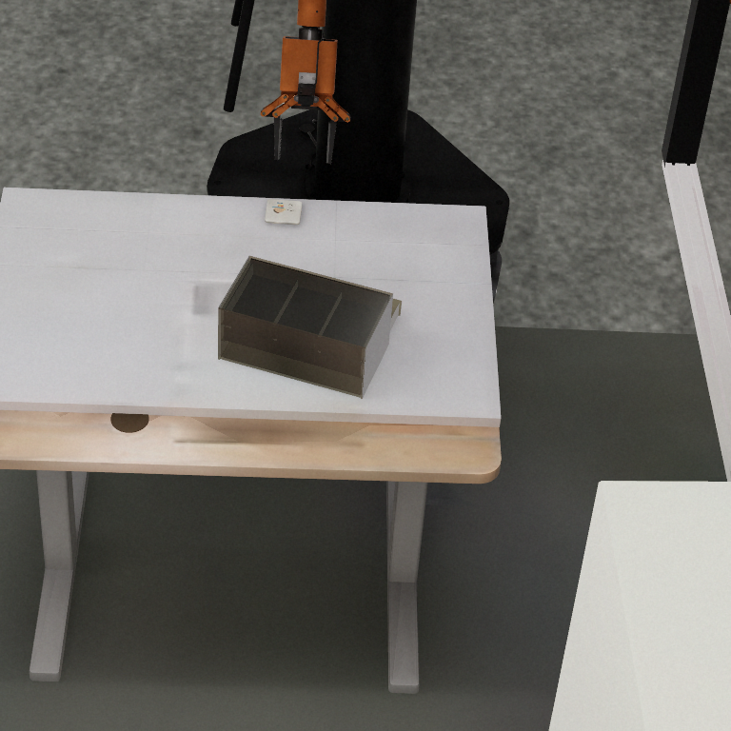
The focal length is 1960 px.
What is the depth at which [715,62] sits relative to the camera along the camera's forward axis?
408.9cm

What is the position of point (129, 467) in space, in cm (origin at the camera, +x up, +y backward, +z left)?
(-14.7, -281.0, 33.8)

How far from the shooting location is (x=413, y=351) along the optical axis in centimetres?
297.6

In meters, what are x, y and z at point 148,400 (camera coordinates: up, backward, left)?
(-0.051, -2.870, 0.317)

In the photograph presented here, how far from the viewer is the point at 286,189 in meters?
3.553

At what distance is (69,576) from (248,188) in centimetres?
76.7

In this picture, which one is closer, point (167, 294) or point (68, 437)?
point (68, 437)

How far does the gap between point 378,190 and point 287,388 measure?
67.8cm

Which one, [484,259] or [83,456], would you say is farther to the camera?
[484,259]

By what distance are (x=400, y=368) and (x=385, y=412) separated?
97 mm

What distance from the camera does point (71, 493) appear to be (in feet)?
10.769

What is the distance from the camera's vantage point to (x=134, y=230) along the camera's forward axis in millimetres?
3145

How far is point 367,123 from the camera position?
335.9 cm

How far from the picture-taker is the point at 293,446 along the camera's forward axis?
9.332 ft

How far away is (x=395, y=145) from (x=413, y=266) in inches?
15.10

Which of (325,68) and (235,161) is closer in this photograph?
(325,68)

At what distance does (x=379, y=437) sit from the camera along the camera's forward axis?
286.8 cm
